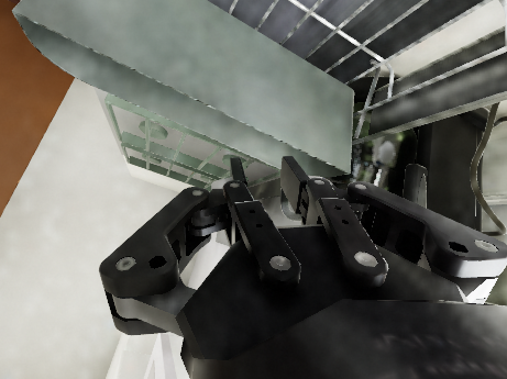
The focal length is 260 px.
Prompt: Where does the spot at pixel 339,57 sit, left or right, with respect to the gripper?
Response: Right

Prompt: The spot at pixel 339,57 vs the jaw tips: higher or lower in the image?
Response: Higher

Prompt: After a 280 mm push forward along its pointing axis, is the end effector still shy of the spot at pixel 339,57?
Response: No

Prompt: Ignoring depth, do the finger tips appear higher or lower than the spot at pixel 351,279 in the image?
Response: Higher

